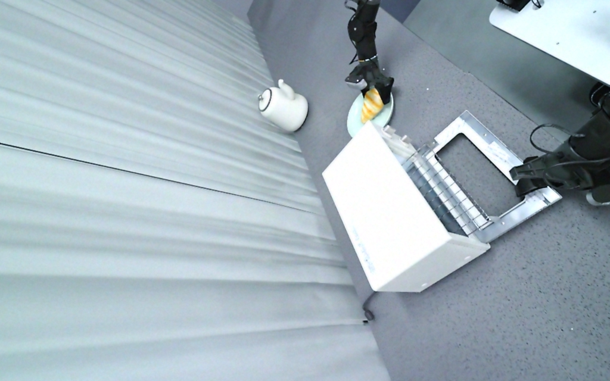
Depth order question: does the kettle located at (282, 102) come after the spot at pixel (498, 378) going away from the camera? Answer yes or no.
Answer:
yes
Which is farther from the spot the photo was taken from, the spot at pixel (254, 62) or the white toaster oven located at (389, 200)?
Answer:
spot at pixel (254, 62)
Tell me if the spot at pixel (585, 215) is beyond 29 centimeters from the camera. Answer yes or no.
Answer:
yes
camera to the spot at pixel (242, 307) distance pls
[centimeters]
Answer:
64.1
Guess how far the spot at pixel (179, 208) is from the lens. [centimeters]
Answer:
75.1
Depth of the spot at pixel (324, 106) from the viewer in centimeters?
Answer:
124.9
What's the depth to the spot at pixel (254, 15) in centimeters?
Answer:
222.3
